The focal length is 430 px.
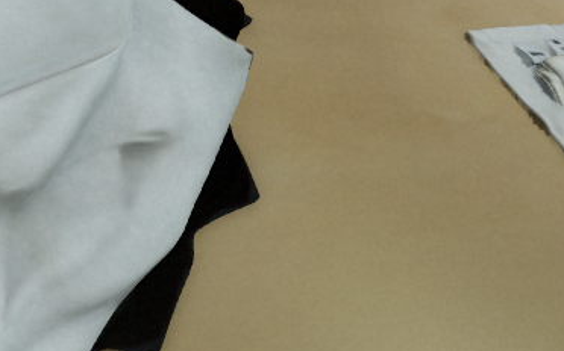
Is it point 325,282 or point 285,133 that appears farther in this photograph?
point 285,133

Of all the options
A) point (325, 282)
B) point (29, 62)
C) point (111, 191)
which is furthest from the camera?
point (325, 282)

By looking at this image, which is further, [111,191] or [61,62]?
[111,191]

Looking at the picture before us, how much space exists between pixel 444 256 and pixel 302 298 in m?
0.108

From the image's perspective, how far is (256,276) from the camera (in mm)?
259

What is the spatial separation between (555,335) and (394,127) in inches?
7.02

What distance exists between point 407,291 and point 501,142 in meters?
0.183

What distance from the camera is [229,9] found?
1.071 feet

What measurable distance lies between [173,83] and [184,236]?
96 mm

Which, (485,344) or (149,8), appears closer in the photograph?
(149,8)

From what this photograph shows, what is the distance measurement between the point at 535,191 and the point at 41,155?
1.169 ft

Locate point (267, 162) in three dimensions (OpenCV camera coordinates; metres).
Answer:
(-0.010, -0.010, 0.304)

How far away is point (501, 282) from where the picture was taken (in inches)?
11.68

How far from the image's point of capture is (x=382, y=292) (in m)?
0.272

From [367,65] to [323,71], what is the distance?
4.9cm

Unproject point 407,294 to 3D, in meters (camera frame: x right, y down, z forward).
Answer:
(0.079, 0.073, 0.276)

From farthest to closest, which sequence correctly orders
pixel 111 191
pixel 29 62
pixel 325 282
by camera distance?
1. pixel 325 282
2. pixel 111 191
3. pixel 29 62

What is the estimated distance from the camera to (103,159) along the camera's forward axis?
0.195 m

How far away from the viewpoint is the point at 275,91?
1.129ft

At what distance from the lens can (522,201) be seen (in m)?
0.342

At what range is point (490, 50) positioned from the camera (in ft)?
1.461

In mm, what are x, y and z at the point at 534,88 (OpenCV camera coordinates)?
(261, -91, 428)

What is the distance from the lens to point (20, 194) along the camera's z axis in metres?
0.166
